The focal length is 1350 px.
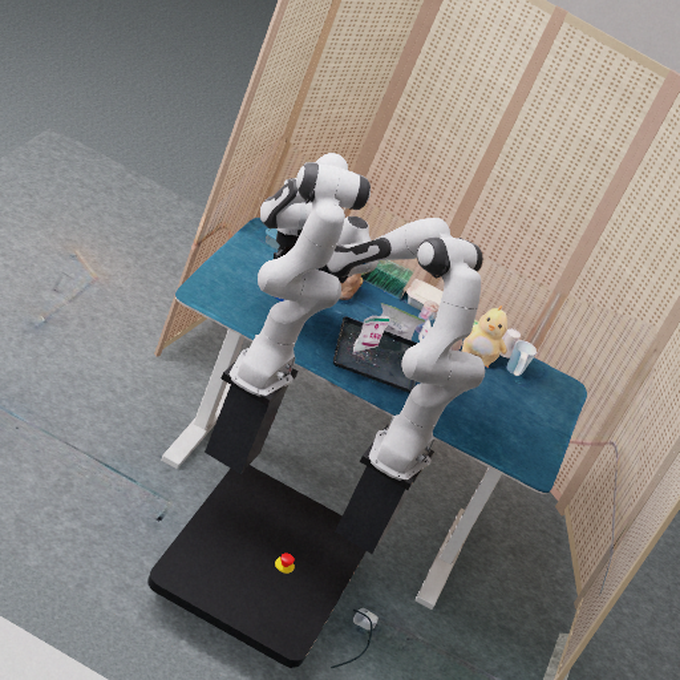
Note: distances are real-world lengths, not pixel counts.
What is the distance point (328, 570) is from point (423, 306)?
3.271 feet

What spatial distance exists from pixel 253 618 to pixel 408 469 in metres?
0.711

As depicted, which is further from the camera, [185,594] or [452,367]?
[185,594]

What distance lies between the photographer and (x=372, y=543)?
4.292 meters

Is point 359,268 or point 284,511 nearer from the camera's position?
point 359,268

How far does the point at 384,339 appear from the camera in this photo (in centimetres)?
462.9

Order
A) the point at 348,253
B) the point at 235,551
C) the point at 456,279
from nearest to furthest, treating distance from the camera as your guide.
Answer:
the point at 456,279
the point at 348,253
the point at 235,551

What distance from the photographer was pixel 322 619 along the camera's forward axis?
436.2 cm

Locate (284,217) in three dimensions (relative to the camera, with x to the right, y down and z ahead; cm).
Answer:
(-17.3, -38.6, 425.1)

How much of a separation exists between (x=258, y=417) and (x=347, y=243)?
61.8 cm

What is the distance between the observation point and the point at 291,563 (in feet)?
13.501

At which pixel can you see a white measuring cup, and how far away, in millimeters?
[517, 367], 4667 millimeters

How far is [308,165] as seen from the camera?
12.759 feet

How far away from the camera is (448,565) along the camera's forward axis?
4.937 metres

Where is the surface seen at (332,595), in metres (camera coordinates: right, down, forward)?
(-0.024, 0.844, 4.462)

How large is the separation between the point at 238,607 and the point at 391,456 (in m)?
0.729

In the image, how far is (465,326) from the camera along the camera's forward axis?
3912 millimetres

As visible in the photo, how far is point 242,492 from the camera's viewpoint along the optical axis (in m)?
4.704
